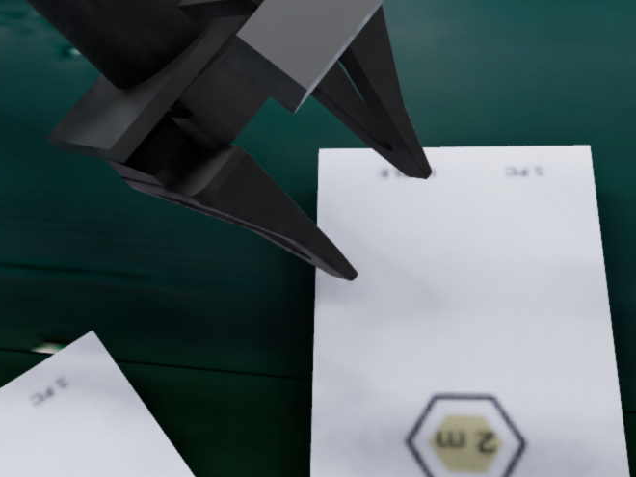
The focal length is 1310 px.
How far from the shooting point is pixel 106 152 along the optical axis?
0.375 metres

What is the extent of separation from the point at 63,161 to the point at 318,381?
17.3cm

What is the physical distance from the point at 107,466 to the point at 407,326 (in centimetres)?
12.2

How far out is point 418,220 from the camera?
0.520m

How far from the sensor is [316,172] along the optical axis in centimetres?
57.0

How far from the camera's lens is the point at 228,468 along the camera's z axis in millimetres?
502

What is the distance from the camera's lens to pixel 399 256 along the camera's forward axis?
20.13 inches

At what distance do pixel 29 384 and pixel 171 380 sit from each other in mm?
60

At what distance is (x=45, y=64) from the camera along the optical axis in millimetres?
612

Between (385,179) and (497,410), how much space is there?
0.107 m

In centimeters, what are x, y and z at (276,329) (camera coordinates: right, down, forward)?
(-1.7, 3.6, 53.0)

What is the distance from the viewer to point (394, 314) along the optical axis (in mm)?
498

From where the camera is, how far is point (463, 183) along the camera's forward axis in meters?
0.528

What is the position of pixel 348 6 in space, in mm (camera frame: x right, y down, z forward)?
(8, -57, 320)

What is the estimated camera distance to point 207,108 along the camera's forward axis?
381mm

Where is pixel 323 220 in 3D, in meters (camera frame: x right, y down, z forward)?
(0.002, -0.007, 0.522)
